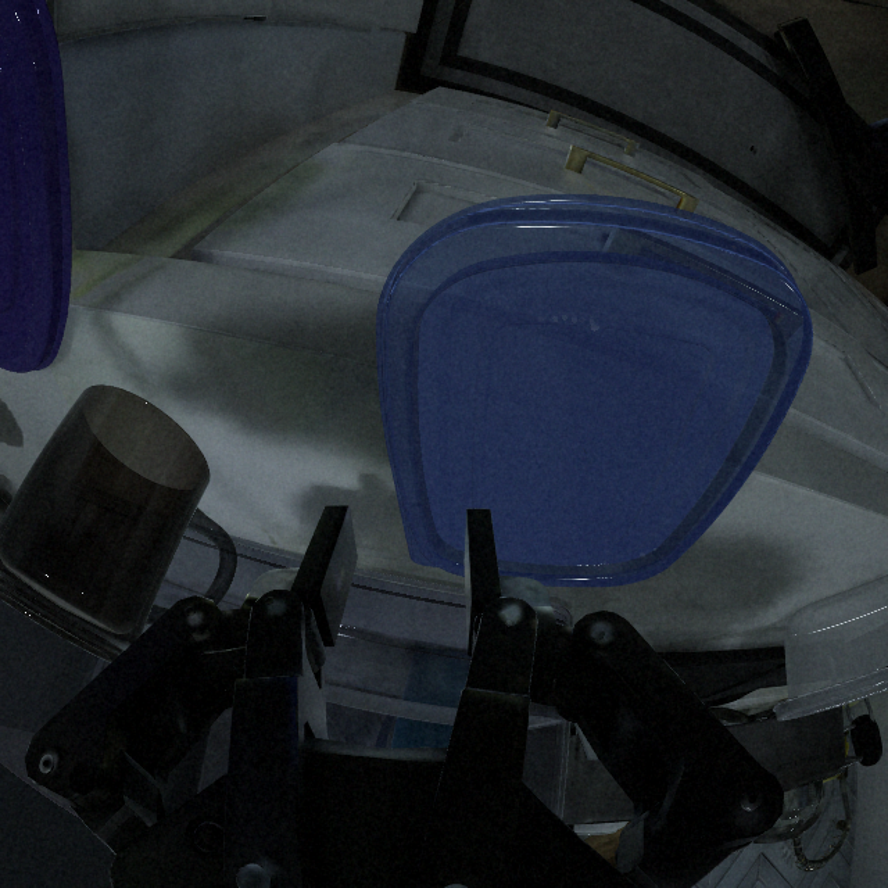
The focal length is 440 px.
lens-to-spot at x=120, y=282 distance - 11.9 cm
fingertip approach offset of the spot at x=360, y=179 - 16.1 cm
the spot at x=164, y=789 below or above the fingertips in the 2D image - below
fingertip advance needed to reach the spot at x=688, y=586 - 3.8 cm
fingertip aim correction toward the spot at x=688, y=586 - 13.8 cm to the right and 7.0 cm down
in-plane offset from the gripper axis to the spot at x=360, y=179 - 3.8 cm to the left and 12.2 cm up
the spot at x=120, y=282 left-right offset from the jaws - 10.2 cm to the left
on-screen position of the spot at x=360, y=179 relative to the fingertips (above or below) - above
